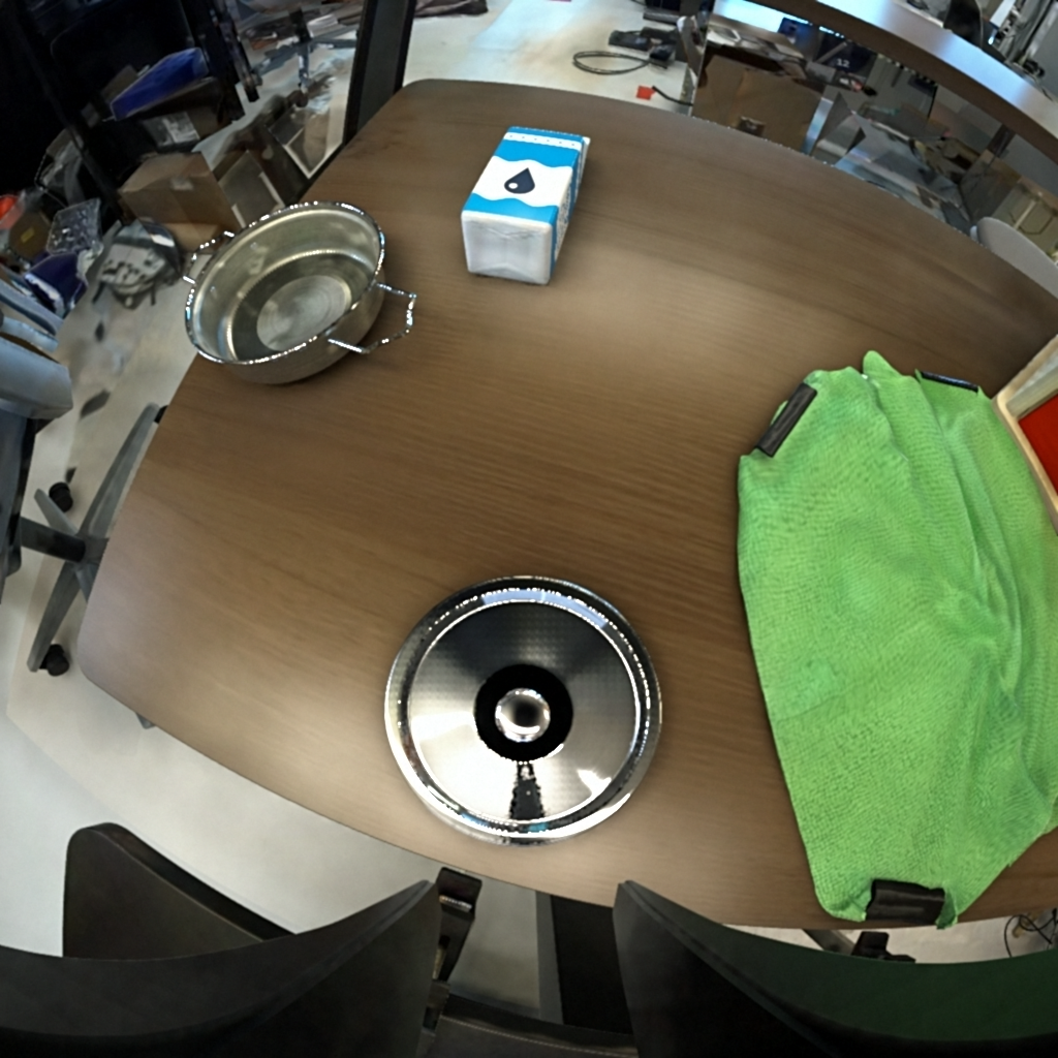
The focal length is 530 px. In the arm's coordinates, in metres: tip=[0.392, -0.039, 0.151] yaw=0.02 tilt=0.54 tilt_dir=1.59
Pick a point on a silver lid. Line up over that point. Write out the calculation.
Silver lid: pixel (560, 690)
Spot straight below the gripper: (529, 795)
Error right in the image: about 0.011 m
Error up in the image: about 0.039 m
Image right, in the arm's axes = (cos(yaw), sin(yaw)) = (cos(0.02), sin(0.02)) = (1.000, 0.020)
Image up, in the arm's axes = (-sin(yaw), cos(yaw)) = (-0.020, 1.000)
Move = error right * image right + error up * image up = 0.011 * (1.000, 0.020) + 0.039 * (-0.020, 1.000) = (0.010, 0.039) m
New position = tip + move = (0.392, -0.039) + (0.010, 0.039) = (0.402, 0.000) m
Distance to move = sqrt(0.010^2 + 0.039^2) = 0.040 m
Lined up to begin with (within 0.02 m)? 0.040 >= 0.02, so no
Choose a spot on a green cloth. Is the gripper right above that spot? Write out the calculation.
Green cloth: pixel (842, 483)
Spot straight below the gripper: (529, 795)
Error right in the image: about 0.136 m
Error up in the image: about 0.117 m
Image right, in the arm's axes = (cos(yaw), sin(yaw)) = (cos(0.02), sin(0.02)) = (1.000, 0.020)
Image up, in the arm's axes = (-sin(yaw), cos(yaw)) = (-0.020, 1.000)
Move = error right * image right + error up * image up = 0.136 * (1.000, 0.020) + 0.117 * (-0.020, 1.000) = (0.134, 0.120) m
New position = tip + move = (0.392, -0.039) + (0.134, 0.120) = (0.526, 0.081) m
Distance to move = sqrt(0.134^2 + 0.120^2) = 0.180 m
Lined up (within 0.02 m)? 0.180 >= 0.02, so no
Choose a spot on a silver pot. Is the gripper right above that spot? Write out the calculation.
Silver pot: pixel (288, 257)
Spot straight below the gripper: (529, 795)
Error right in the image: about -0.126 m
Error up in the image: about 0.248 m
Image right, in the arm's axes = (cos(yaw), sin(yaw)) = (cos(0.02), sin(0.02)) = (1.000, 0.020)
Image up, in the arm's axes = (-sin(yaw), cos(yaw)) = (-0.020, 1.000)
Move = error right * image right + error up * image up = -0.126 * (1.000, 0.020) + 0.248 * (-0.020, 1.000) = (-0.131, 0.245) m
New position = tip + move = (0.392, -0.039) + (-0.131, 0.245) = (0.261, 0.206) m
Distance to move = sqrt((-0.131)^2 + 0.245^2) = 0.278 m
Lined up (within 0.02 m)? 0.278 >= 0.02, so no
